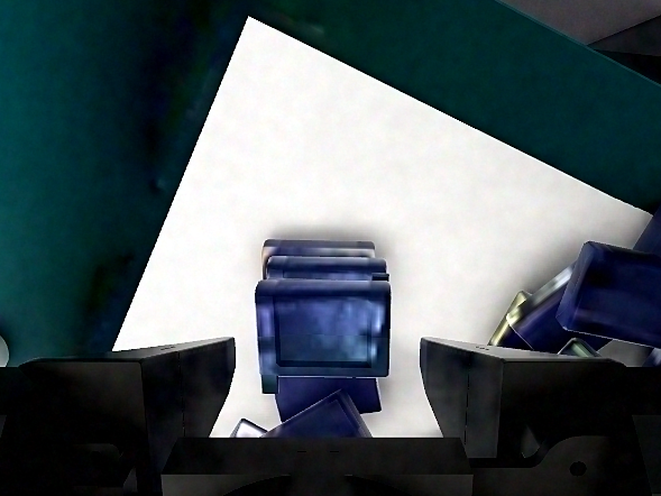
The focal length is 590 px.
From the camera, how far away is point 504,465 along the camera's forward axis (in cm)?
11.1

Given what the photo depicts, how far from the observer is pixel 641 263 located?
8.21 inches

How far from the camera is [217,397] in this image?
17.6cm

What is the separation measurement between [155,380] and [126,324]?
0.149 meters

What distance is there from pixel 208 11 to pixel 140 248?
0.104 m

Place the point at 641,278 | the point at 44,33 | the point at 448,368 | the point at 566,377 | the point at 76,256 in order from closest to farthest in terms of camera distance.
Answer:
the point at 566,377, the point at 448,368, the point at 641,278, the point at 44,33, the point at 76,256

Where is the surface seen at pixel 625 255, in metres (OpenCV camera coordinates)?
(0.105, 0.003, 0.209)

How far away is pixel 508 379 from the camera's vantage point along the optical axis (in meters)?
0.126

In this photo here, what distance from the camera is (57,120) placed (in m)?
0.242

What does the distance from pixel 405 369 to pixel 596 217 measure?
107mm

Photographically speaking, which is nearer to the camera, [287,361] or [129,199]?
[287,361]

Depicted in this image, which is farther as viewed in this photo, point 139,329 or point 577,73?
point 139,329

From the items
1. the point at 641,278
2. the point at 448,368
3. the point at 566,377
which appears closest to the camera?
the point at 566,377

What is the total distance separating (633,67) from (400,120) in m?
0.652

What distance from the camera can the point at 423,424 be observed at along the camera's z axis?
0.285 metres

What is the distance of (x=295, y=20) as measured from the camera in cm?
22.4

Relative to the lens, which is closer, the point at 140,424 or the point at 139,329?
the point at 140,424

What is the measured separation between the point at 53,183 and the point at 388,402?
0.589 ft

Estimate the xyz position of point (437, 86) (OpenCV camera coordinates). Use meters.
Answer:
(0.042, -0.063, 0.231)

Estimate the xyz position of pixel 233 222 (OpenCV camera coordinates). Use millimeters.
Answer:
(-41, -11, 252)

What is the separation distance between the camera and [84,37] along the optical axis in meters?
0.230

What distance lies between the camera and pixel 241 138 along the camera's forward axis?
23.9 centimetres
